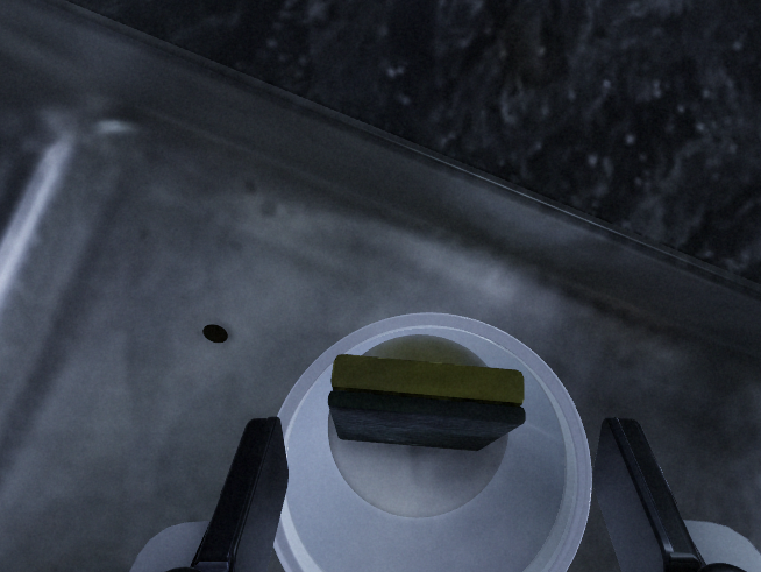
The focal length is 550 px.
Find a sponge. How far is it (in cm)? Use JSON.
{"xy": [375, 401], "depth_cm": 18.9}
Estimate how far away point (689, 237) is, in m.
0.139
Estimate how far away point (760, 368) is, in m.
0.260
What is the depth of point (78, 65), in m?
0.196
